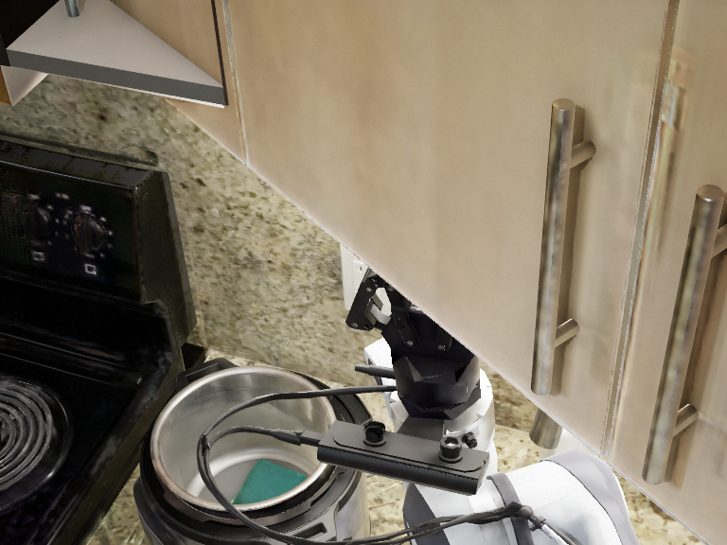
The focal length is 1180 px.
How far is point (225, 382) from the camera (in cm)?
132.3
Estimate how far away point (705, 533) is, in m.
0.688
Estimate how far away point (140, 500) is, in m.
1.248
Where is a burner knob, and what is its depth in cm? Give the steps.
Pixel: (81, 232)
Edge pixels: (83, 214), (92, 248)
Size in pixels = √((92 - 83)² + (248 - 214)²) = 35 px
Actual size ≈ 4.3 cm
Depth = focal length × actual size / size in pixels = 1180 × 4.3 / 35 = 145.0 cm
